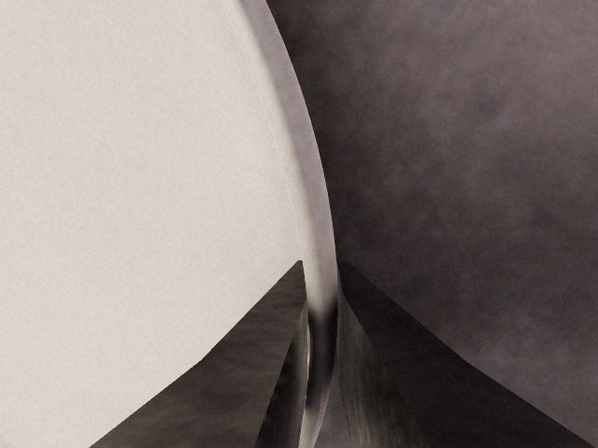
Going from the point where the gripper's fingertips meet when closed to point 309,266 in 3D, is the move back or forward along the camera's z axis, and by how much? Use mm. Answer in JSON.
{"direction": "back", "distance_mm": 24}

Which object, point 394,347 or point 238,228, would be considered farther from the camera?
point 238,228

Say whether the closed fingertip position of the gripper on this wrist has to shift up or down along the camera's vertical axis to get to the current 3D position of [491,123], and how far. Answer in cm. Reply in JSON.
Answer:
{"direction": "up", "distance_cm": 3.6}

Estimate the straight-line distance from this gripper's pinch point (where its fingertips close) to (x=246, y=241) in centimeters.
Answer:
2.4

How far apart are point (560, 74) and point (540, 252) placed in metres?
0.042

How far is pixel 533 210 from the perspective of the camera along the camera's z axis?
140 millimetres

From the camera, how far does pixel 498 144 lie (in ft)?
0.453

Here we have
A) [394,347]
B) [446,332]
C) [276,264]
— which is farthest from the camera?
[446,332]

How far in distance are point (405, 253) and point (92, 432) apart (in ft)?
0.358

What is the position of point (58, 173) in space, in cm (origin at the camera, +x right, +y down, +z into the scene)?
(-6.0, -1.3, 14.7)

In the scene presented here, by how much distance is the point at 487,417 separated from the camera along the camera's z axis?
0.059m

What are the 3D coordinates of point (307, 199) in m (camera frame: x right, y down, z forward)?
(0.001, -0.003, 0.080)

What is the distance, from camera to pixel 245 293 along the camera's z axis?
0.424 feet

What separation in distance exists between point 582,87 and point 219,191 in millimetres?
79

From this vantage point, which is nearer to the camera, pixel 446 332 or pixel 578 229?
pixel 578 229

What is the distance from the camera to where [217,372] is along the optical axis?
0.221ft

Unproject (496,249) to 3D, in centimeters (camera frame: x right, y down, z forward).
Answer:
(4.9, 0.6, 14.8)

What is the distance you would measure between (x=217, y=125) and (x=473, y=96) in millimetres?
61

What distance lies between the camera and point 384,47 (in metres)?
0.143

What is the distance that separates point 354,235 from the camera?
167mm

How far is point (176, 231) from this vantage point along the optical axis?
0.134 meters

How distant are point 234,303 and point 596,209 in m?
0.083

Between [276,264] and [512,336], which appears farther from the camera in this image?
[512,336]

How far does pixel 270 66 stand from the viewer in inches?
2.99

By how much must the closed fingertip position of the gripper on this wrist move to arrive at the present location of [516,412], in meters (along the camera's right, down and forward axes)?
(0.018, 0.007, -0.047)

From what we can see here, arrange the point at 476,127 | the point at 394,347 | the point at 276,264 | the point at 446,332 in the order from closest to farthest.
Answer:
1. the point at 394,347
2. the point at 276,264
3. the point at 476,127
4. the point at 446,332
